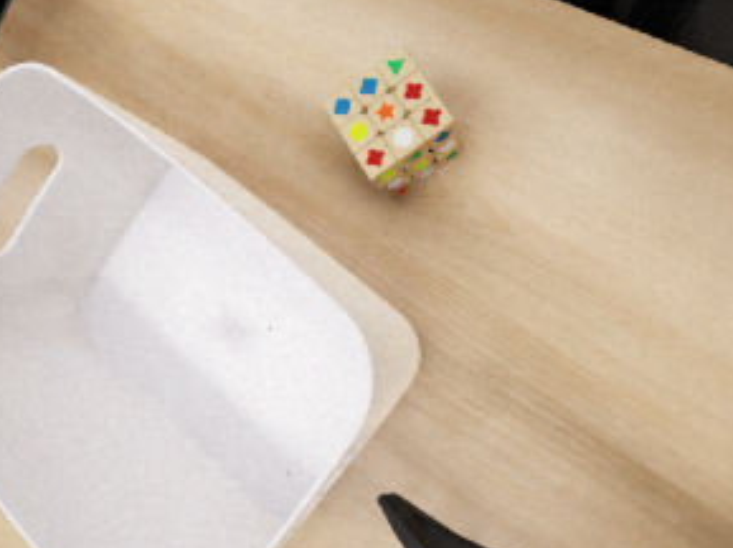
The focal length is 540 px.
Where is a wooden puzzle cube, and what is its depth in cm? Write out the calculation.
Position in the image: (381, 102)
Opposite edges: (361, 76), (430, 174)
Size in pixels = √((430 − 361)² + (174 − 76)²) = 120 px
True size ≈ 7.4 cm
Depth = focal length × true size / size in pixels = 540 × 7.4 / 120 = 33.3 cm
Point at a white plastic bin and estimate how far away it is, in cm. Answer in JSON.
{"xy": [143, 366], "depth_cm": 40.8}
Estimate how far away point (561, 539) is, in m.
0.317
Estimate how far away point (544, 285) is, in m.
0.328
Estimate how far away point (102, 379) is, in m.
0.388
